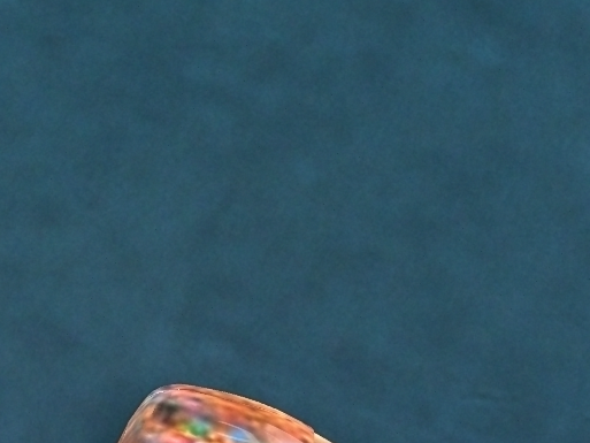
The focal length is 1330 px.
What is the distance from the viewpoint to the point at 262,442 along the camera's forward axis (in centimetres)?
30.8

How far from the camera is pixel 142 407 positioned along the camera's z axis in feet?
1.042

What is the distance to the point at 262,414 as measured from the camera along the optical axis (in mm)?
316

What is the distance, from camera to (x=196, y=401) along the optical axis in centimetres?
31.3
